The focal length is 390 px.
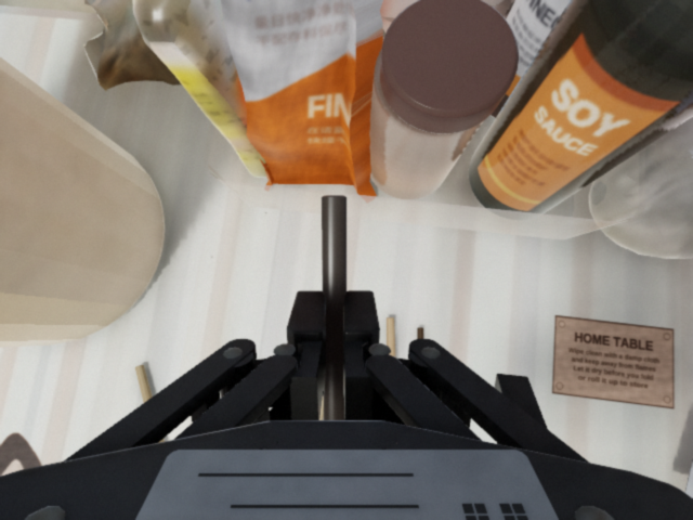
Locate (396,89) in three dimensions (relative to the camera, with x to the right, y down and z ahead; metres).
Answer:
(0.021, -0.071, 0.164)

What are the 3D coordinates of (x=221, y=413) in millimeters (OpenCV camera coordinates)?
(-20, 25, 64)

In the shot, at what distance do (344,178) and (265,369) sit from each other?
0.22m

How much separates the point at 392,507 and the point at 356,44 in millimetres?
184

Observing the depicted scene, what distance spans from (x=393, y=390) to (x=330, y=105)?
18.3 centimetres

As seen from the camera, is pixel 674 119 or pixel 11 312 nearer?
pixel 674 119

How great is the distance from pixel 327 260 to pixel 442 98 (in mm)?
102

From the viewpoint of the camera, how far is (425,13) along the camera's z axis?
168mm

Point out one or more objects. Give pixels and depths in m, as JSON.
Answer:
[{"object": "spice jar brown lid", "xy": [436, 98], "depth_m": 0.162}]

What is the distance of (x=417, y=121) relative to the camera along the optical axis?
172 millimetres

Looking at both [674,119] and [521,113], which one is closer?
[674,119]

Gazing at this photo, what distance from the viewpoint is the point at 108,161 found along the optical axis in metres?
0.23

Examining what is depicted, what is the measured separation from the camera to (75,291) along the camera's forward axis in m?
0.21

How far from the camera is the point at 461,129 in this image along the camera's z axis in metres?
0.17

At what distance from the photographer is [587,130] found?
0.530ft

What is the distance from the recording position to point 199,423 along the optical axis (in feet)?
0.20

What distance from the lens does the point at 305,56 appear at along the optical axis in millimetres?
184

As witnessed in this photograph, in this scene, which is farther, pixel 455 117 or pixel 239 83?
pixel 239 83
